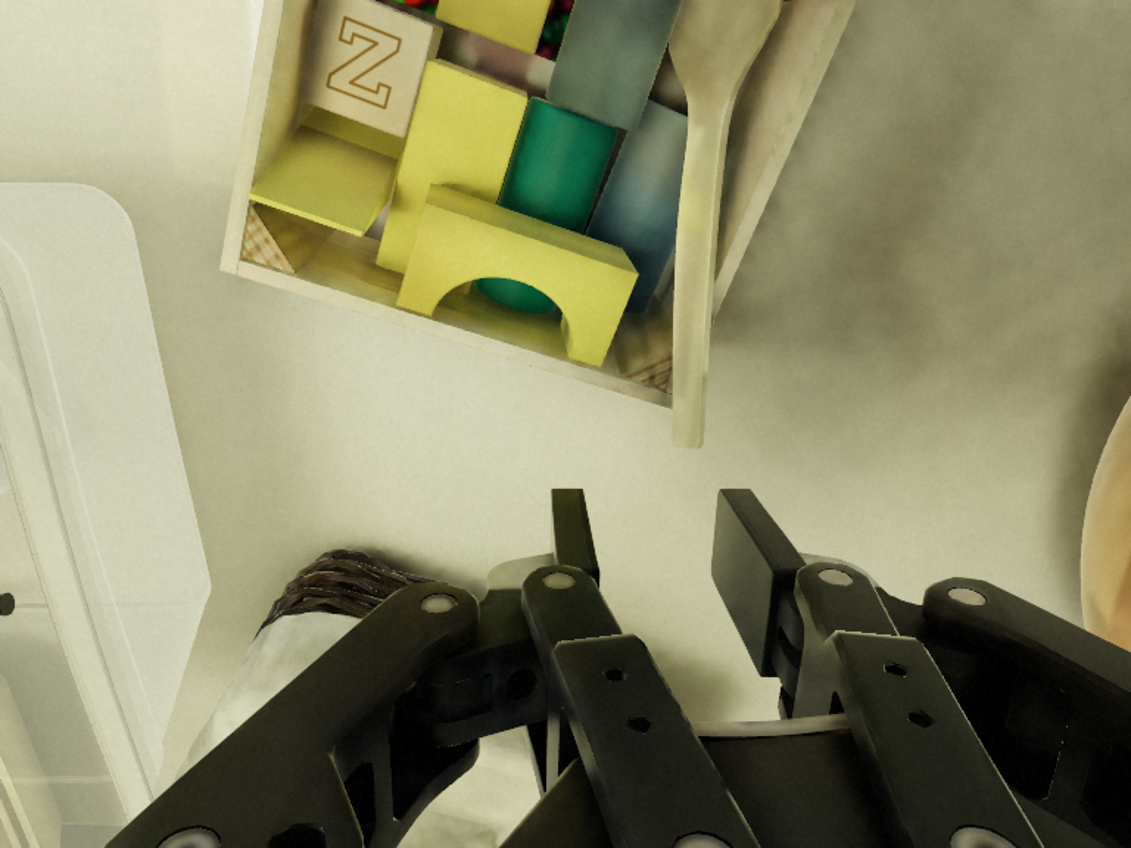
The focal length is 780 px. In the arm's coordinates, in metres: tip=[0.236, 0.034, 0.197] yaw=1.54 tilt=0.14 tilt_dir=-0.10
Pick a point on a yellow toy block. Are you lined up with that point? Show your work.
Yellow toy block: at (449, 150)
Going straight down, the gripper lands at: (593, 332)
Gap right in the image ≈ -0.048 m
Gap up in the image ≈ 0.066 m
Image right, in the arm's axes = (cos(yaw), sin(yaw)) = (cos(1.54), sin(1.54)) = (0.031, 1.000)
Image up, in the arm's axes = (-sin(yaw), cos(yaw)) = (-1.000, 0.031)
Move = gap right * image right + gap up * image up = -0.048 * (0.031, 1.000) + 0.066 * (-1.000, 0.031) = (-0.067, -0.046) m
Goal = tip + move = (0.236, 0.034) + (-0.067, -0.046) = (0.169, -0.012) m
Length of the move = sqrt((-0.067)^2 + (-0.046)^2) = 0.081 m
Lined up (within 0.02 m)? 0.081 >= 0.02, so no
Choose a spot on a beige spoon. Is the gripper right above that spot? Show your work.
Beige spoon: at (716, 68)
Going straight down, the gripper lands at: (593, 332)
Gap right in the image ≈ 0.028 m
Gap up in the image ≈ 0.090 m
Image right, in the arm's axes = (cos(yaw), sin(yaw)) = (cos(1.54), sin(1.54)) = (0.031, 1.000)
Image up, in the arm's axes = (-sin(yaw), cos(yaw)) = (-1.000, 0.031)
Move = gap right * image right + gap up * image up = 0.028 * (0.031, 1.000) + 0.090 * (-1.000, 0.031) = (-0.089, 0.031) m
Goal = tip + move = (0.236, 0.034) + (-0.089, 0.031) = (0.147, 0.065) m
Length of the move = sqrt((-0.089)^2 + 0.031^2) = 0.094 m
Lined up (within 0.02 m)? 0.094 >= 0.02, so no
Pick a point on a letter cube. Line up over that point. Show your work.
Letter cube: at (355, 77)
Going straight down, the gripper lands at: (593, 332)
Gap right in the image ≈ -0.074 m
Gap up in the image ≈ 0.084 m
Image right, in the arm's axes = (cos(yaw), sin(yaw)) = (cos(1.54), sin(1.54)) = (0.031, 1.000)
Image up, in the arm's axes = (-sin(yaw), cos(yaw)) = (-1.000, 0.031)
Move = gap right * image right + gap up * image up = -0.074 * (0.031, 1.000) + 0.084 * (-1.000, 0.031) = (-0.086, -0.071) m
Goal = tip + move = (0.236, 0.034) + (-0.086, -0.071) = (0.150, -0.037) m
Length of the move = sqrt((-0.086)^2 + (-0.071)^2) = 0.112 m
Lined up to begin with (within 0.02 m)? 0.112 >= 0.02, so no
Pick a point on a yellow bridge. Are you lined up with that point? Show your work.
Yellow bridge: at (550, 265)
Going straight down, the gripper lands at: (593, 332)
Gap right in the image ≈ -0.020 m
Gap up in the image ≈ 0.040 m
Image right, in the arm's axes = (cos(yaw), sin(yaw)) = (cos(1.54), sin(1.54)) = (0.031, 1.000)
Image up, in the arm's axes = (-sin(yaw), cos(yaw)) = (-1.000, 0.031)
Move = gap right * image right + gap up * image up = -0.020 * (0.031, 1.000) + 0.040 * (-1.000, 0.031) = (-0.041, -0.019) m
Goal = tip + move = (0.236, 0.034) + (-0.041, -0.019) = (0.195, 0.015) m
Length of the move = sqrt((-0.041)^2 + (-0.019)^2) = 0.045 m
Lined up (within 0.02 m)? 0.045 >= 0.02, so no
